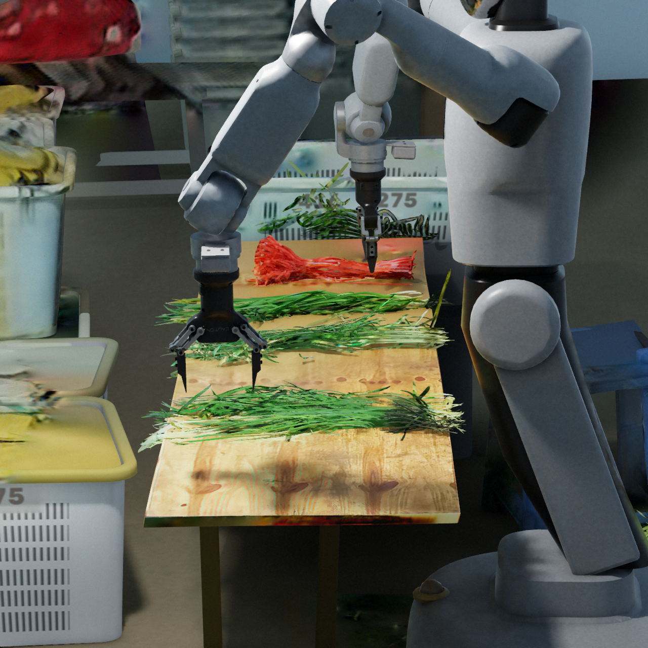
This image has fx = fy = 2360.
* **farther from viewpoint the point at (545, 22) vs the point at (21, 448):** The point at (21, 448).
* **farther item, the point at (618, 510) vs the point at (339, 7):** The point at (618, 510).
* **the point at (212, 303) depth value:** 3.49 metres.
* **depth of the point at (161, 378):** 6.14 metres.
* **the point at (618, 510) / the point at (545, 22) distance:** 0.80 metres.
* **camera-to-point at (186, 188) distance:** 3.45 metres.
* **point-to-point distance the point at (212, 303)–the point at (21, 448):** 1.09 metres.
